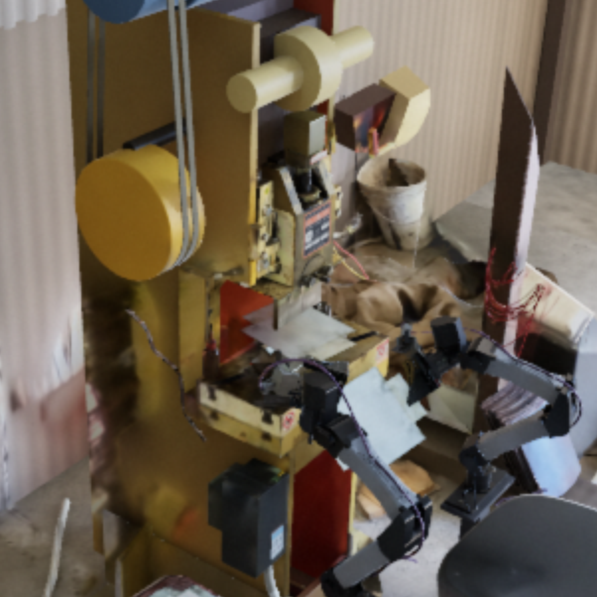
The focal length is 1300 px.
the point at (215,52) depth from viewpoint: 2.73 m
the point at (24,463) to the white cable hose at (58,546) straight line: 0.32 m
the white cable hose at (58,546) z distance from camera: 3.83 m
